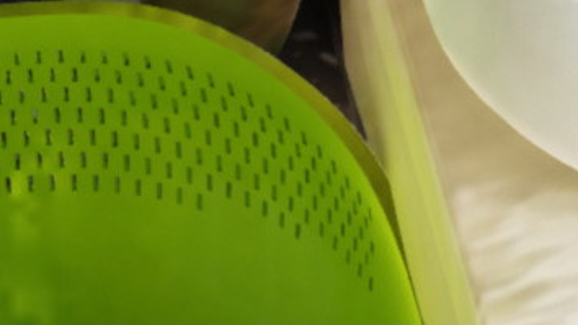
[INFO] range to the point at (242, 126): 1083 mm
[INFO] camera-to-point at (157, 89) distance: 1086 mm
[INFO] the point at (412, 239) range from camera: 1017 mm
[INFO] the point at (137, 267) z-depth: 1106 mm
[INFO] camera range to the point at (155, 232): 1103 mm
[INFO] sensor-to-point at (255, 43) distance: 1122 mm
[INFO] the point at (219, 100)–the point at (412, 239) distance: 81 mm
